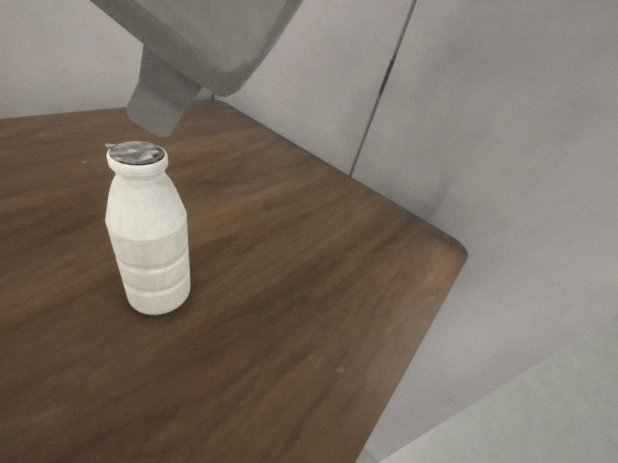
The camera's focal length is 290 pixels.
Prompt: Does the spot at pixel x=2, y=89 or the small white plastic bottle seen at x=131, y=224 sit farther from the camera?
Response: Between the small white plastic bottle seen at x=131, y=224 and the spot at pixel x=2, y=89, the one that lies farther from the camera is the spot at pixel x=2, y=89.

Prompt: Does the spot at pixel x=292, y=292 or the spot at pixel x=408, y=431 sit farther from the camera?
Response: Between the spot at pixel x=408, y=431 and the spot at pixel x=292, y=292, the one that lies farther from the camera is the spot at pixel x=408, y=431.

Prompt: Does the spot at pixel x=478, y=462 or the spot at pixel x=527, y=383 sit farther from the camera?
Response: Between the spot at pixel x=527, y=383 and the spot at pixel x=478, y=462, the one that lies farther from the camera is the spot at pixel x=527, y=383.

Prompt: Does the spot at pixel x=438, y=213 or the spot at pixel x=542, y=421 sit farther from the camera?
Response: Between the spot at pixel x=542, y=421 and the spot at pixel x=438, y=213, the one that lies farther from the camera is the spot at pixel x=542, y=421.

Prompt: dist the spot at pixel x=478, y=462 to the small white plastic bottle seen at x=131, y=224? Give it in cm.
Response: The vector from the spot at pixel x=478, y=462 to the small white plastic bottle seen at x=131, y=224 has a length of 120.6 cm.

